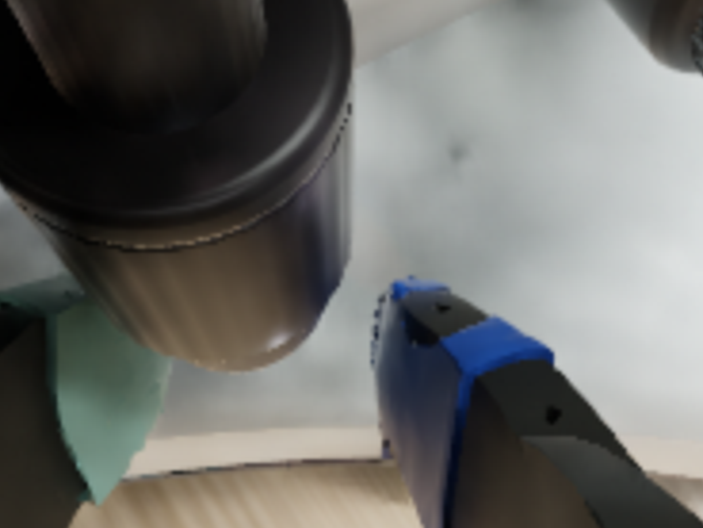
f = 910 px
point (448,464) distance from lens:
93mm
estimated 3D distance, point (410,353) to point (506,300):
49mm
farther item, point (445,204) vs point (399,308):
Point (445,204)
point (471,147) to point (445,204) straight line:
10mm
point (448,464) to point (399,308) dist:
18mm
